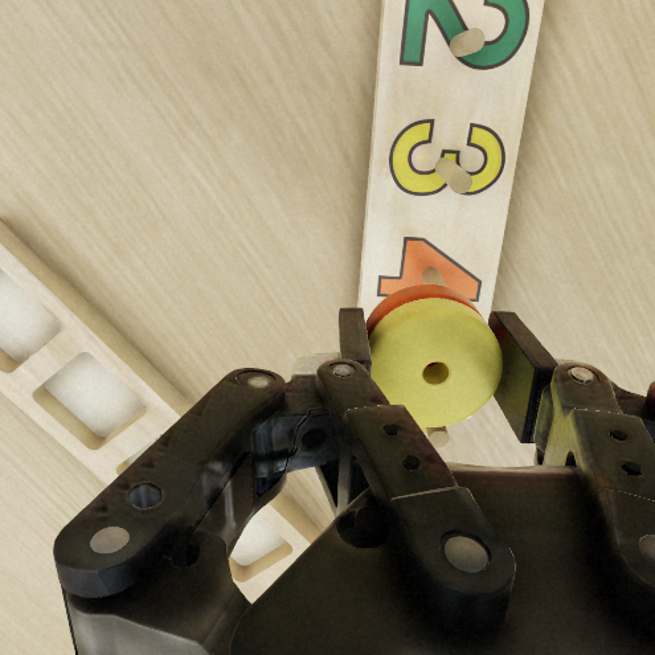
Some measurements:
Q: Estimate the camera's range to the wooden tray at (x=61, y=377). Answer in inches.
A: 9.9
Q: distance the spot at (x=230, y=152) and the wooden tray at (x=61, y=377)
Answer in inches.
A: 5.1
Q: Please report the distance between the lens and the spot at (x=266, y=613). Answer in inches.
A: 2.8
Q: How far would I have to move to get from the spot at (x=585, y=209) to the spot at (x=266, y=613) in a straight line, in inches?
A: 8.2
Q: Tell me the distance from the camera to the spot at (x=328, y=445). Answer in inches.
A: 4.8
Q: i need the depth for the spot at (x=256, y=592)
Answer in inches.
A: 11.3
